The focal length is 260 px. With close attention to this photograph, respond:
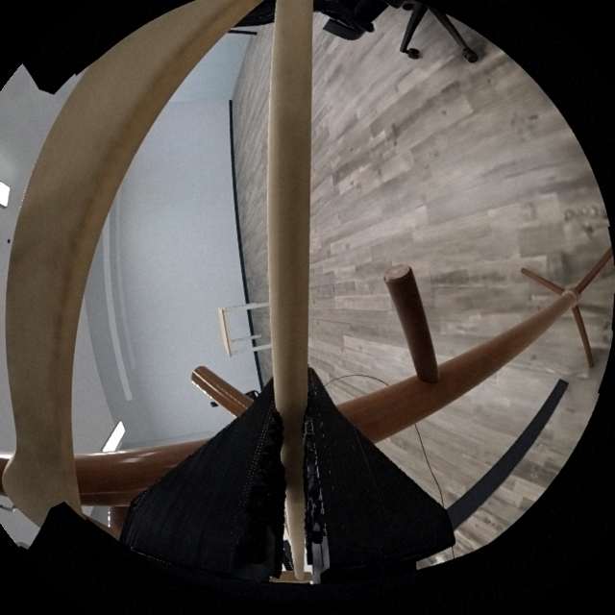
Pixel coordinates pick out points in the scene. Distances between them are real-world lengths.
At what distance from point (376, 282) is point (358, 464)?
1.524 m

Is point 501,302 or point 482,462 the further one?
point 482,462

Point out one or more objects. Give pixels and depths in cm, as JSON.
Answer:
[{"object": "brown wooden coat rack", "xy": [415, 395], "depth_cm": 15.1}]

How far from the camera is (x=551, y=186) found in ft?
1.643

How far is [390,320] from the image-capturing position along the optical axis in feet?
4.691

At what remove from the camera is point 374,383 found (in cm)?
166.5

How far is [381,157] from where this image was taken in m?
1.229

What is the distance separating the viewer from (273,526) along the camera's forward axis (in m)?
0.061

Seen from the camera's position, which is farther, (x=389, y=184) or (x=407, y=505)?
(x=389, y=184)

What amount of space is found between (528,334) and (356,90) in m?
1.745

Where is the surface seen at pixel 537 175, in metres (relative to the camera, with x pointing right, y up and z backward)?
(0.760, 0.436, -0.533)

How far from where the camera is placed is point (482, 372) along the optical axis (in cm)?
17.8

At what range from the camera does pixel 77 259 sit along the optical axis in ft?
0.117

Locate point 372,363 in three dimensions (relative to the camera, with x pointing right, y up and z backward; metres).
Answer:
(0.431, -0.374, -1.659)

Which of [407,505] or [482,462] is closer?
[407,505]

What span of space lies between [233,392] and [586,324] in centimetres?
96.8

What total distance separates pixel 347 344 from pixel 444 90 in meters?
1.739

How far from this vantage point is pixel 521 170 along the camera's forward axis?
584mm
